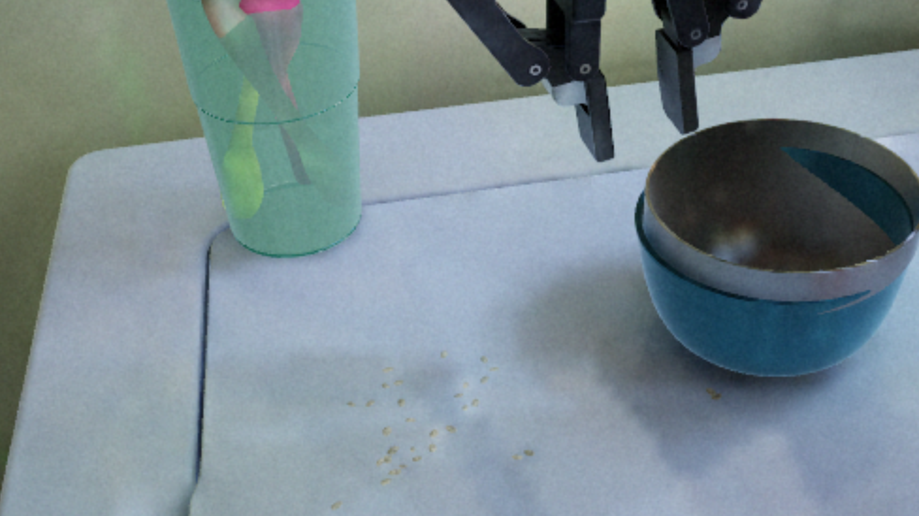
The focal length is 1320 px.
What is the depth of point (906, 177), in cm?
56.1
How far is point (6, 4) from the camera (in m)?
0.736
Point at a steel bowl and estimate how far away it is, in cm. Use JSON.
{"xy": [793, 240], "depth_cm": 61.1}
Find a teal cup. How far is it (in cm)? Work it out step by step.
Pixel: (264, 68)
Opposite edges: (192, 96), (357, 86)
Apparent size = sqrt((357 - 192)^2 + (96 - 86)^2) = 165 px
Real size: about 7.5 cm
Distance from the camera = focal length * real size / apparent size = 1320 * 7.5 / 165 = 60.0 cm
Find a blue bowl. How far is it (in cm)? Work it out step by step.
Pixel: (750, 321)
Opposite edges: (642, 267), (873, 333)
Apparent size = sqrt((873 - 642)^2 + (333 - 267)^2) = 240 px
Real size: about 9.8 cm
Distance from the camera = focal length * real size / apparent size = 1320 * 9.8 / 240 = 53.9 cm
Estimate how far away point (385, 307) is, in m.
0.608
